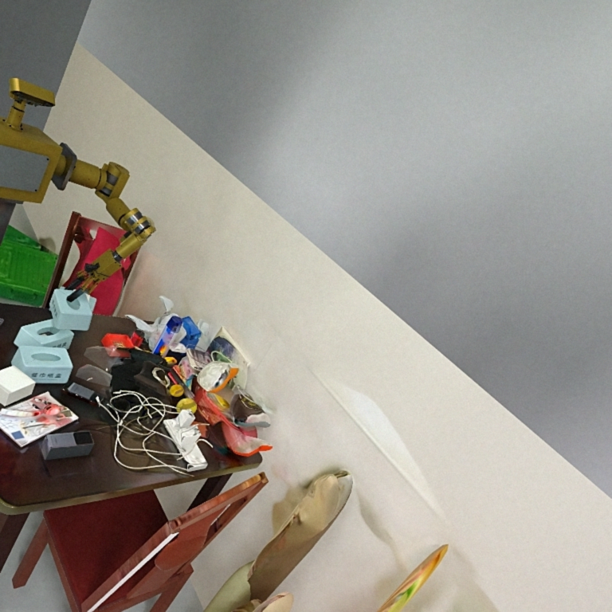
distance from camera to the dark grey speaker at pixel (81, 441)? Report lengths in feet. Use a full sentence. Relative to the camera, the dark grey speaker at pixel (81, 441) sits at a depth of 4.4 feet.
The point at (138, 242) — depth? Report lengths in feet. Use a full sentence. The point at (138, 242) appears at a camera distance of 5.5 feet.
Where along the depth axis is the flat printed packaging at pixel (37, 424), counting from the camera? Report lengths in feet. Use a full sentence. The flat printed packaging at pixel (37, 424) is at a depth of 4.5 feet.
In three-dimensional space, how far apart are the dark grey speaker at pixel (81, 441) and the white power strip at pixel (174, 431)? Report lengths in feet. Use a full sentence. Taking depth into account, the dark grey speaker at pixel (81, 441) and the white power strip at pixel (174, 431) are 1.2 feet apart.
